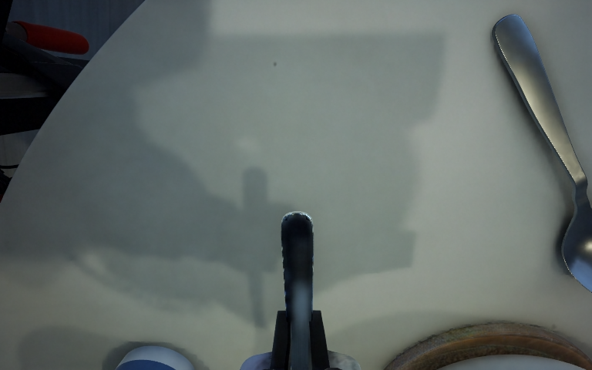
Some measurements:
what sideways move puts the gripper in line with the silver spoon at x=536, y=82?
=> 0.120 m right.
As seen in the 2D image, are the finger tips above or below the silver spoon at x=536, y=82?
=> Below.
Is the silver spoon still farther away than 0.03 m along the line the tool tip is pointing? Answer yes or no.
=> No.
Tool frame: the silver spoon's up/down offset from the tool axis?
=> 0.124 m up.
